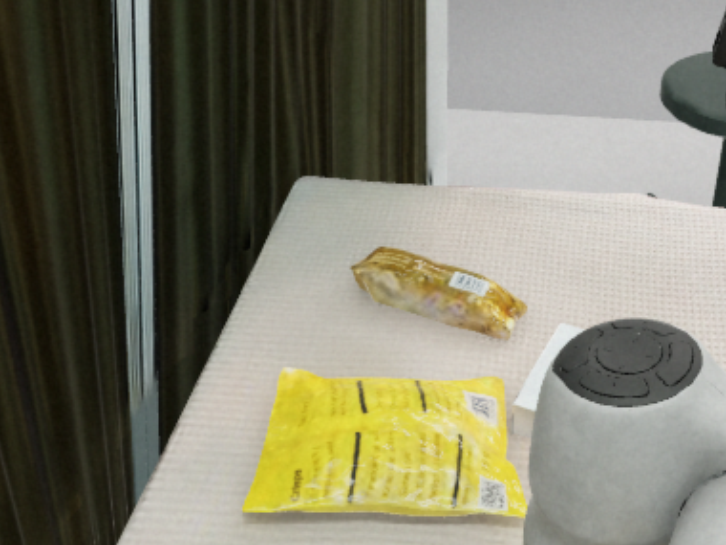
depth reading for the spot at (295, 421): 98.3 cm
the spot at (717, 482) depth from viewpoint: 49.6 cm
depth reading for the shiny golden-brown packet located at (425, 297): 112.7 cm
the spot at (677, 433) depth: 48.6 cm
